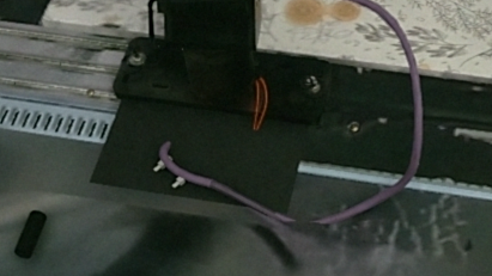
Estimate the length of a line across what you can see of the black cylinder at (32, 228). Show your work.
Real span: about 4.1 cm
Endpoints: (21, 257), (39, 211)
Span in pixels = sqrt((39 - 21)^2 + (257 - 211)^2) = 49 px
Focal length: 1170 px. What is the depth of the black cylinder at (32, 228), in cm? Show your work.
Distance = focal length * real span / span in pixels = 1170 * 4.1 / 49 = 97.9 cm
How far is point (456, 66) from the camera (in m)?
1.100
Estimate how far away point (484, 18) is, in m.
1.137
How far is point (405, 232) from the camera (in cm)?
98.1
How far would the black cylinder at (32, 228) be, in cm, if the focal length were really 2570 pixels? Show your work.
Distance = focal length * real span / span in pixels = 2570 * 4.1 / 49 = 215.0 cm
